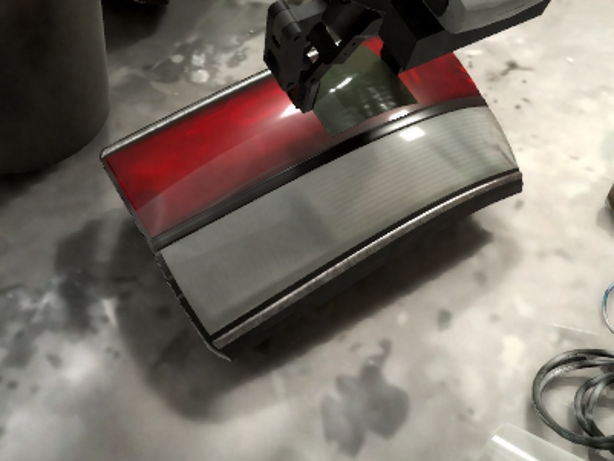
depth from camera for the spot at (299, 284) -> About 53.5 cm.
Depth estimate for the spot at (129, 305), please. -> About 58.5 cm.
So how far away from us is the spot at (172, 17) in this picture? -> About 78.1 cm.
Tell me how far into the scene the spot at (420, 414) sits, measured from the camera. -> About 53.9 cm.
Tell me the distance from the camera to the spot at (28, 317). -> About 57.7 cm.
